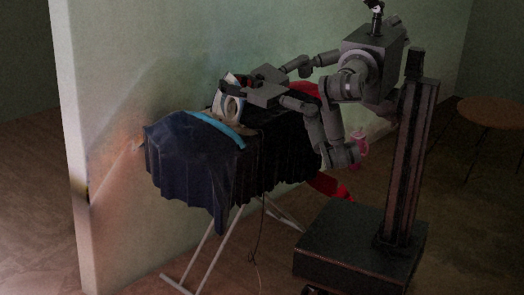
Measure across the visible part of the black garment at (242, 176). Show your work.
Physical span ≈ 33.8 cm
Opposite edges: (240, 207), (246, 135)
Apparent span = √((246 - 240)² + (207 - 135)²) = 72 px
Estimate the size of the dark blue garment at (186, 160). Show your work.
Physical span ≈ 49.6 cm
Opposite edges: (143, 130), (234, 193)
Apparent span = √((234 - 143)² + (193 - 130)²) = 111 px
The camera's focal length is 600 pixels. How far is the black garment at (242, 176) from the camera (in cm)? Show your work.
Distance from the camera = focal length × physical span / apparent span = 600 × 33.8 / 72 = 281.7 cm
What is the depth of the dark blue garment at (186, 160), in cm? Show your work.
Distance from the camera = focal length × physical span / apparent span = 600 × 49.6 / 111 = 268.1 cm
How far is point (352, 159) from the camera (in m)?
2.319
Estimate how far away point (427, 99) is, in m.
2.434
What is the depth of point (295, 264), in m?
2.800
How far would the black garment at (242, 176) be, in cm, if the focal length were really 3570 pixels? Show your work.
Distance from the camera = focal length × physical span / apparent span = 3570 × 33.8 / 72 = 1675.9 cm
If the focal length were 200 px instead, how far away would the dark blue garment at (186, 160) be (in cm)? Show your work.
Distance from the camera = focal length × physical span / apparent span = 200 × 49.6 / 111 = 89.4 cm
